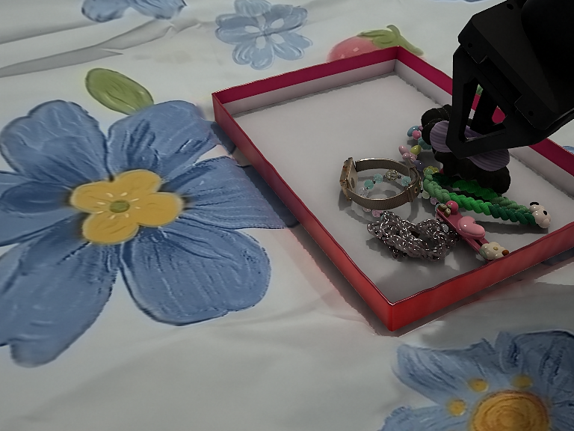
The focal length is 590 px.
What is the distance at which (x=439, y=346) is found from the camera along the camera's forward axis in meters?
0.336

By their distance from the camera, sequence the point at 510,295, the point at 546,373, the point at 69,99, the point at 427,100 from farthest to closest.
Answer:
the point at 427,100 → the point at 69,99 → the point at 510,295 → the point at 546,373

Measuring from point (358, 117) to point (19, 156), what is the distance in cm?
30.2

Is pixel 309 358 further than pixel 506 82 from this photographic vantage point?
Yes

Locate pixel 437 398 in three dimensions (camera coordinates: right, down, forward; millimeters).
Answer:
(79, 95, 309)

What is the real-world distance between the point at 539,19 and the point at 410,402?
7.93 inches

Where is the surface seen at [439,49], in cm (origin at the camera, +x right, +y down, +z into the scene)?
(17.1, -18.6, 66.4)

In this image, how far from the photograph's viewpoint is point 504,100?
1.020 ft

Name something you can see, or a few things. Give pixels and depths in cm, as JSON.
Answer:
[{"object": "chain necklace", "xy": [404, 245], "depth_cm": 41.6}, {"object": "wristwatch", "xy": [350, 173], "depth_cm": 46.9}, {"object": "green braided hair tie", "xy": [536, 212], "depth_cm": 43.9}, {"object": "pink hair clip", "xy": [474, 235], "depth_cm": 41.9}, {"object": "translucent bead bracelet", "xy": [404, 182], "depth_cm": 46.6}]

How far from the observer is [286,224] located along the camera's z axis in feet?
1.475

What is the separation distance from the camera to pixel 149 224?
44.4 cm

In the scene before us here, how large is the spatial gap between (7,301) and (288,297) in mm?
181

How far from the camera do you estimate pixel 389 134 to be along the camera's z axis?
1.784 feet

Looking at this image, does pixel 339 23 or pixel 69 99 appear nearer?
pixel 69 99

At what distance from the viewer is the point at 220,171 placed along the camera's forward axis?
48.9cm

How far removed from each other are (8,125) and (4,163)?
0.161 feet

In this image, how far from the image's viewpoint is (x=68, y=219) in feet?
1.436

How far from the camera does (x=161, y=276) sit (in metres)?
0.405
